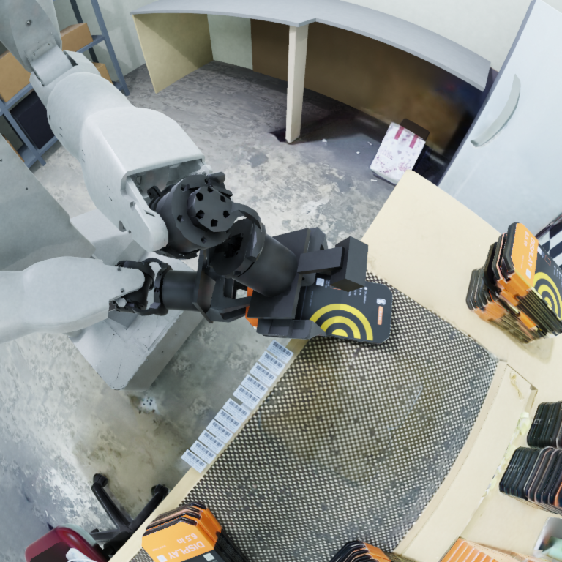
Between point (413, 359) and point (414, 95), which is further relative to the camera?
point (414, 95)

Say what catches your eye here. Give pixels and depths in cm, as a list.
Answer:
- beige board (437, 534): 27.0 cm
- mesh mat (413, 415): 34.6 cm

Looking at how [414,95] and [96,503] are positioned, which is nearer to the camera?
[96,503]

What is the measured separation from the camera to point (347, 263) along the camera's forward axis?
24.4cm

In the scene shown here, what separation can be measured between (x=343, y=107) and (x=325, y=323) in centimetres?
187.5

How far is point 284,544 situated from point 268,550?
0.082ft

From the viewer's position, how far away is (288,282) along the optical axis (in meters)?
0.294

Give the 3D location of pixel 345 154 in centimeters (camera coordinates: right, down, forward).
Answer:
(37.2, -72.4, 152.0)

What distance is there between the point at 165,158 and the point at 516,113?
1.108 meters

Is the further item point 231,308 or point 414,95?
point 414,95

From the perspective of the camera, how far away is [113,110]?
0.227 m

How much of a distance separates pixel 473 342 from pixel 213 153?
1.557 meters

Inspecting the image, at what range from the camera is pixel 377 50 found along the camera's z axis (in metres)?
1.252

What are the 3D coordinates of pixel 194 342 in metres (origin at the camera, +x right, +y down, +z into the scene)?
(-0.350, 0.247, 1.113)

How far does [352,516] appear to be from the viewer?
0.957 feet

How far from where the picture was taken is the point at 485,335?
390mm

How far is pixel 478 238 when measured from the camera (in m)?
0.460

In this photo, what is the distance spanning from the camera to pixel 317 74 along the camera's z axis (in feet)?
5.362
